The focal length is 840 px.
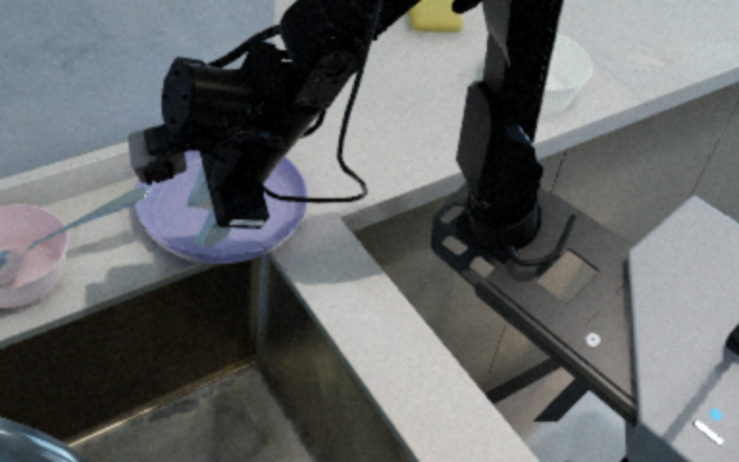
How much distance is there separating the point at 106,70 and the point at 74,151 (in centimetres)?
11.0

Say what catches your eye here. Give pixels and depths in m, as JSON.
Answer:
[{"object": "pink bowl", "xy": [24, 220], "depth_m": 0.916}]

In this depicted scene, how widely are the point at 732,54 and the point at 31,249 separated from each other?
110.0 cm

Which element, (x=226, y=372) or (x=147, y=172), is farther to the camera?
(x=226, y=372)

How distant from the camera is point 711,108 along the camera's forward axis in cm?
146.7

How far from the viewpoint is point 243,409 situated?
1.06 meters

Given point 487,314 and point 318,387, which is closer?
point 318,387

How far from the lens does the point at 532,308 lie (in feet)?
3.24

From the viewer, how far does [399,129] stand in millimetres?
1138

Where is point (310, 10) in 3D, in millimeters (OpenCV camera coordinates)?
(-46, -172, 653)

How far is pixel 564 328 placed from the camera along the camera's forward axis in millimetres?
971

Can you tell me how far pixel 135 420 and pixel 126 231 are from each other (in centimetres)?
24.0

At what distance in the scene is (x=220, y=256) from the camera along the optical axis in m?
0.91

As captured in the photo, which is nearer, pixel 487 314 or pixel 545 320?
pixel 545 320

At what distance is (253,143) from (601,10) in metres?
0.90

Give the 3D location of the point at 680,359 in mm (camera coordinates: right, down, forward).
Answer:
(336, 138, 908)

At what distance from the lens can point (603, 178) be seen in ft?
4.63

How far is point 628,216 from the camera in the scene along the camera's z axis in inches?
62.10
